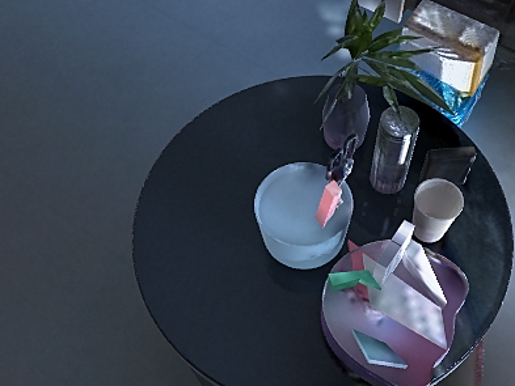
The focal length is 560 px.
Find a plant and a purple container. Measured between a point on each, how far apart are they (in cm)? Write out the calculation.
Plant: pixel (347, 96), depth ≈ 105.7 cm
Purple container: pixel (379, 287), depth ≈ 94.3 cm
Gap across the image ≈ 34.5 cm
Depth gap = 105.7 − 94.3 = 11.4 cm
Straight-line distance = √(gap across the image² + depth gap²) = √(34.5² + 11.4²) = 36.3 cm
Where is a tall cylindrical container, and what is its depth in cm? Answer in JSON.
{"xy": [400, 136], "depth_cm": 95.8}
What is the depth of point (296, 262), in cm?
100.4
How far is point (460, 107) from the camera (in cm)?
161.7
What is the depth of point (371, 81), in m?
0.96
